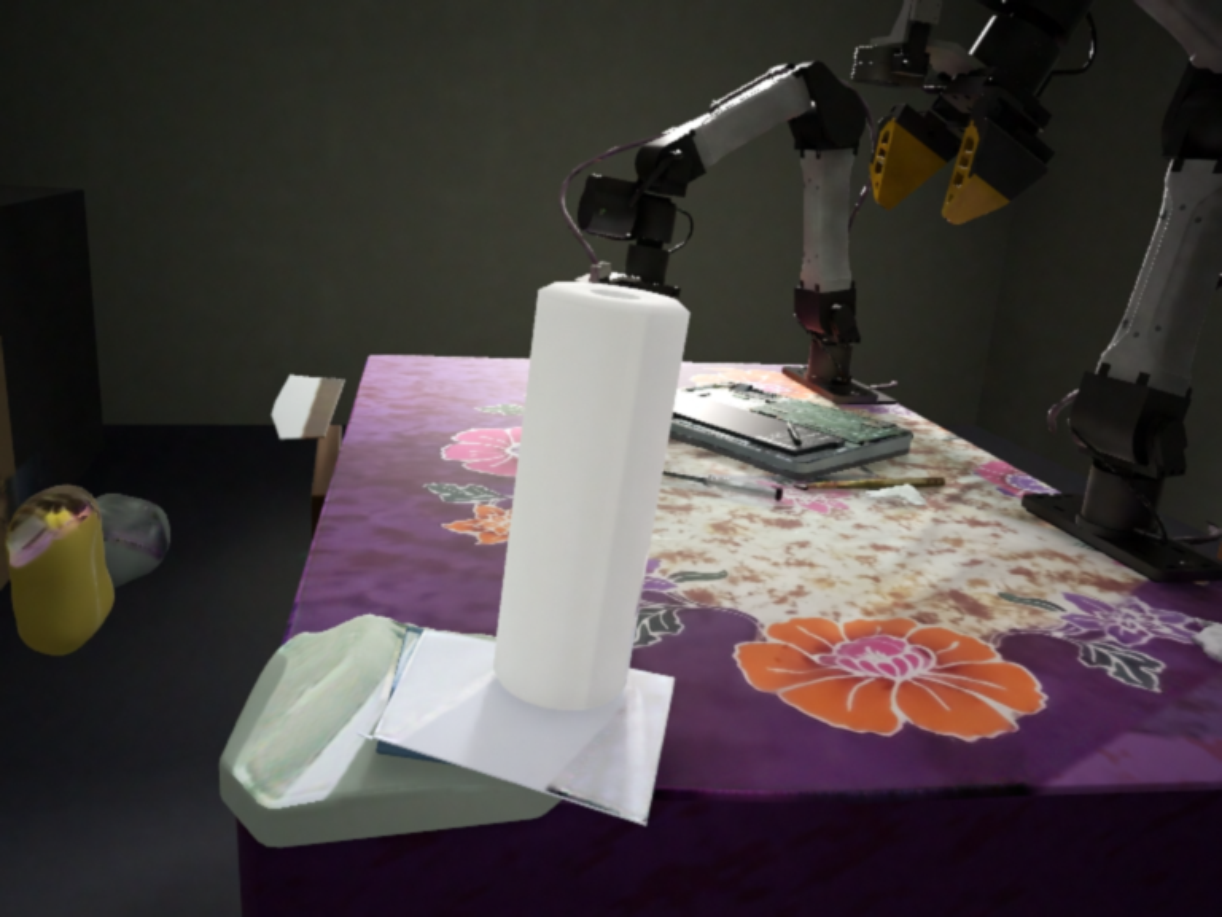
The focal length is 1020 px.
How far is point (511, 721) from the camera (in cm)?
52.0
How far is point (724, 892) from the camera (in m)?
0.552
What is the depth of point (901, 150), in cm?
79.9
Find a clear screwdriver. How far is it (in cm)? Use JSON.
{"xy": [759, 489], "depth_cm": 100.5}
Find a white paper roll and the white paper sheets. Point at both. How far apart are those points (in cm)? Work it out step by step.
White paper roll: pixel (592, 537), depth ≈ 50.7 cm
White paper sheets: pixel (492, 734), depth ≈ 50.7 cm
Offset in the image plane ≈ 11.0 cm
Depth offset = 50.7 - 50.7 = 0.0 cm
Distance = √(offset in the image plane² + depth offset²) = √(11.0² + 0.0²) = 11.0 cm
